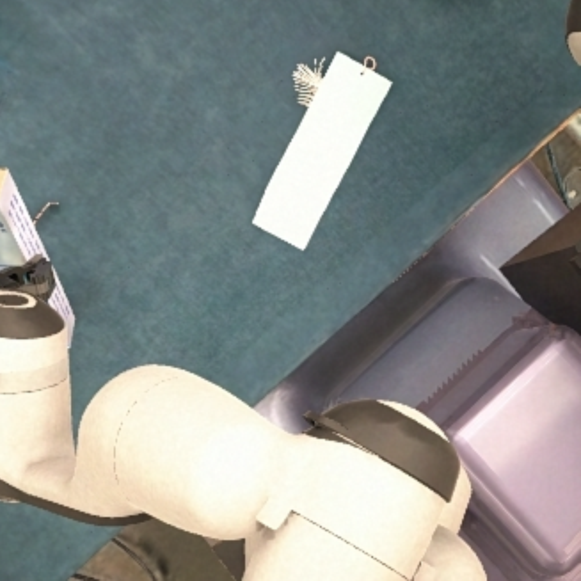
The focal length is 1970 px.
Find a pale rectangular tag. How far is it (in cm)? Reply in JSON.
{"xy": [302, 178], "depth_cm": 213.5}
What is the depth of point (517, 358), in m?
2.119
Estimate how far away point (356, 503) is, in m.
1.395
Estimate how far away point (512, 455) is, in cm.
209.3
